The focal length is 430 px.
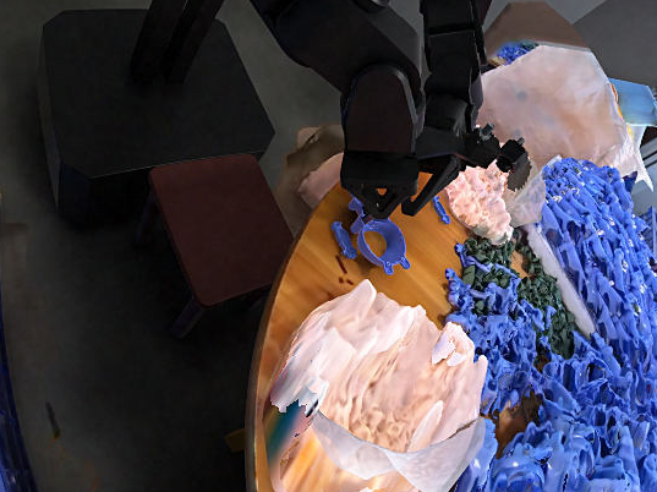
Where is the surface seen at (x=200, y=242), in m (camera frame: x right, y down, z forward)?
(-0.268, -0.009, 0.876)

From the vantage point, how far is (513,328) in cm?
52.0

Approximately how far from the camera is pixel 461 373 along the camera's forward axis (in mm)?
401

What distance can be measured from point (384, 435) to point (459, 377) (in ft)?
0.336

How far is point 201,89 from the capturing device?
3.722 feet

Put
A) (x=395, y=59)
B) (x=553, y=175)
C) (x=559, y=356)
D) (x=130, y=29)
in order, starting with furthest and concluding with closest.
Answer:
1. (x=130, y=29)
2. (x=553, y=175)
3. (x=559, y=356)
4. (x=395, y=59)

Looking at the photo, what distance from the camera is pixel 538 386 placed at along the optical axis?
508mm

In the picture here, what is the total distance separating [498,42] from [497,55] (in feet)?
0.177

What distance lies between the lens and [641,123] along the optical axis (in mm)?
905

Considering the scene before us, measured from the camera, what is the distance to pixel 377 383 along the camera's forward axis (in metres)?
0.376

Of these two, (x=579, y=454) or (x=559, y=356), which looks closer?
(x=579, y=454)

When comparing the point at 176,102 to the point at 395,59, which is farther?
the point at 176,102

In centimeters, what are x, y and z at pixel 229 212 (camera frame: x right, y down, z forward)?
(-22.1, -7.6, 95.0)

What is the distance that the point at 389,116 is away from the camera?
12.37 inches

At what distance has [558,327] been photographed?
2.033 ft

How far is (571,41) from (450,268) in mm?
874

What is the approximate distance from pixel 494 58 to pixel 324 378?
44.71 inches
